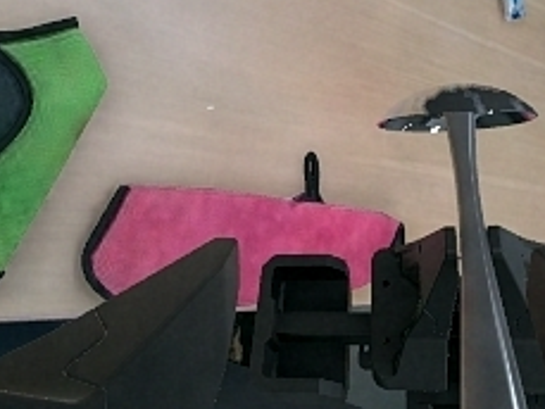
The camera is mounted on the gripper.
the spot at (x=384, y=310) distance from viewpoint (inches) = 10.3
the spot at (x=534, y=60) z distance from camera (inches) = 34.2
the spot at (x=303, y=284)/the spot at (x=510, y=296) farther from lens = spot at (x=303, y=284)
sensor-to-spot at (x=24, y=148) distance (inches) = 16.0
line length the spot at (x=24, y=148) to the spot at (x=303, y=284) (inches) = 8.5
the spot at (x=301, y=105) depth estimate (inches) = 23.4
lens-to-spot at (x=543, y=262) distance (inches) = 3.9
